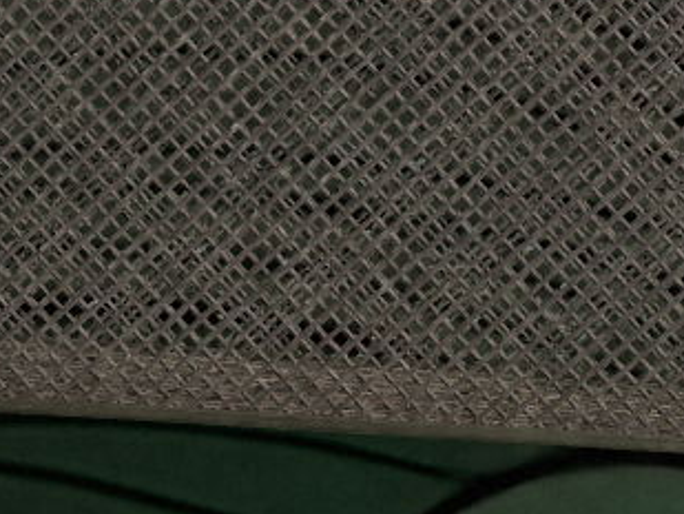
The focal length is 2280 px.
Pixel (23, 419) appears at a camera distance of 0.485 metres.
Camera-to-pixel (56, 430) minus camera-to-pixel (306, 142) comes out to 0.121 metres.
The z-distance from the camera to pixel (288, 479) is 0.485 metres.
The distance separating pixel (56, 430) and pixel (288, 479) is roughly 0.051 metres.
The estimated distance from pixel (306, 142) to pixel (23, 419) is 0.146 metres.
